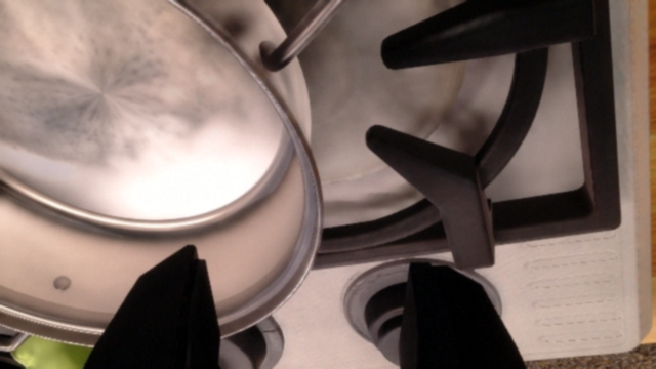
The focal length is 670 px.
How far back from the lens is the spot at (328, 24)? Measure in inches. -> Around 5.4 inches.
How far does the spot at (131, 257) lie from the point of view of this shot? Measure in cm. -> Maybe 16.3 centimeters.
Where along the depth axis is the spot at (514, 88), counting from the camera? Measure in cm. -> 13.6 centimeters, roughly.
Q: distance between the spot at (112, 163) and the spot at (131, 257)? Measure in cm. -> approx 2.5 centimeters
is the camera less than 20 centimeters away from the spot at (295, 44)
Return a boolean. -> True
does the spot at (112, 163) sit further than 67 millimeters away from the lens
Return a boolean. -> True
